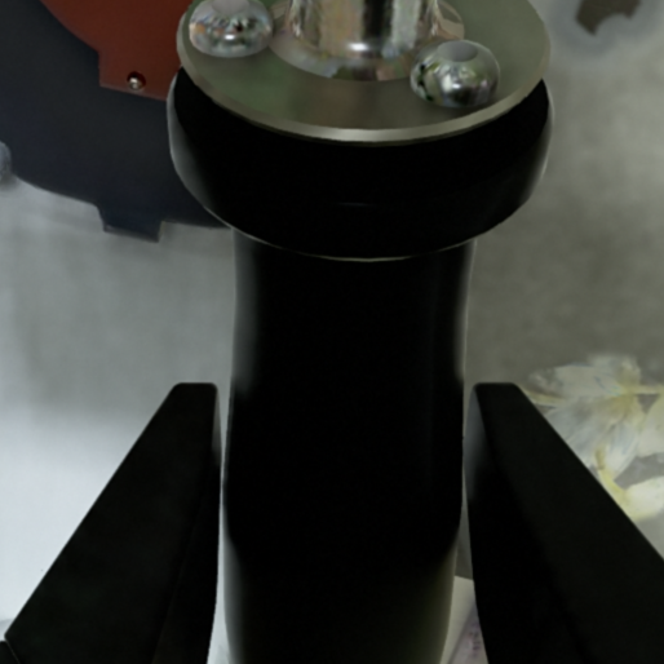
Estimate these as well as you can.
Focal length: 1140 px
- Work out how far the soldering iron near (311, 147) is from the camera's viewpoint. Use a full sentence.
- The camera sees the soldering iron near (311, 147) at a depth of 7.0 centimeters.
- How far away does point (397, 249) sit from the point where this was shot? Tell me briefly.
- The depth at point (397, 249) is 7.1 centimeters.
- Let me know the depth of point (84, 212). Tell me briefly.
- The range from the camera to point (84, 212) is 26.3 centimeters.
